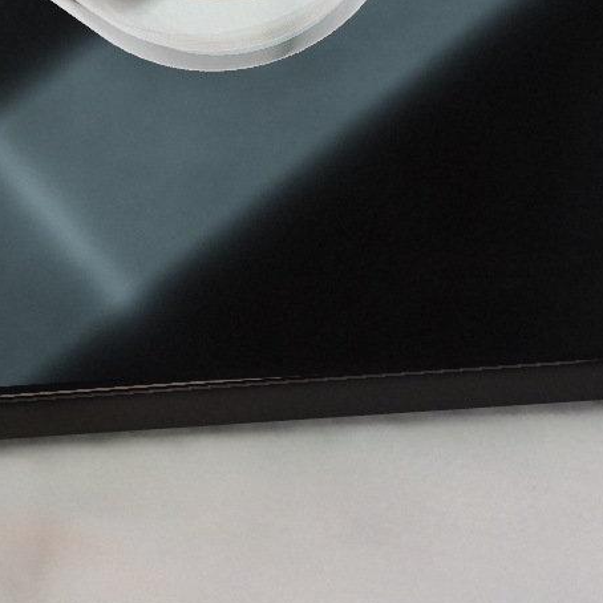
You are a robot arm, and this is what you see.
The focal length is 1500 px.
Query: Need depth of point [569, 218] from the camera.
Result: about 23.4 cm
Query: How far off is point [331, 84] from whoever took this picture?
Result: about 24.7 cm
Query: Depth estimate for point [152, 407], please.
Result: about 23.6 cm
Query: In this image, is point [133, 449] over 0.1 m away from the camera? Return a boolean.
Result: true
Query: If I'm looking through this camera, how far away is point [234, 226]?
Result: about 24.1 cm
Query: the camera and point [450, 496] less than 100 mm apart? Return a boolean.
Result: false
